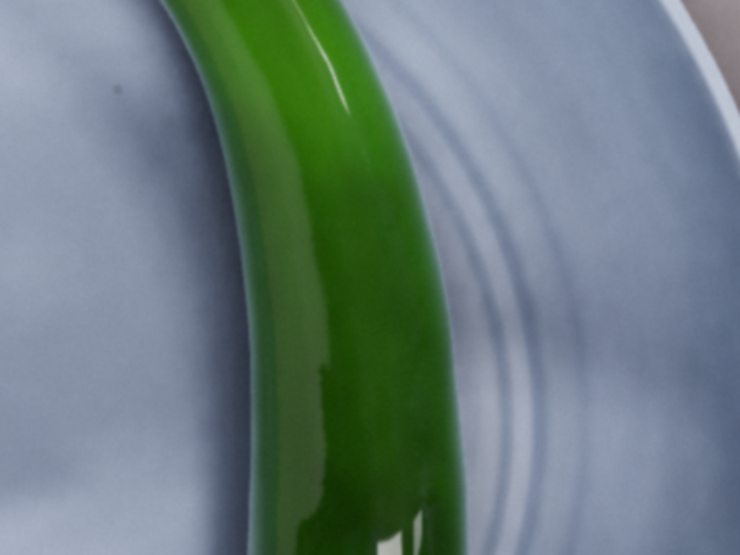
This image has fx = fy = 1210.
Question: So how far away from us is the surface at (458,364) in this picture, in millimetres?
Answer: About 162 mm.

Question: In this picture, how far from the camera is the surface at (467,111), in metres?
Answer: About 0.156 m.

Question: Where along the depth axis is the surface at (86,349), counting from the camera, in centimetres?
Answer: About 16.1 cm.

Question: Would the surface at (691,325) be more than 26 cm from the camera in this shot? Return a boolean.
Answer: False

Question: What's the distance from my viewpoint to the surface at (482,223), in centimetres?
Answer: About 15.9 cm.

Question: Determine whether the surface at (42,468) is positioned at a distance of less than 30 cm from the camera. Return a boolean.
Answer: True

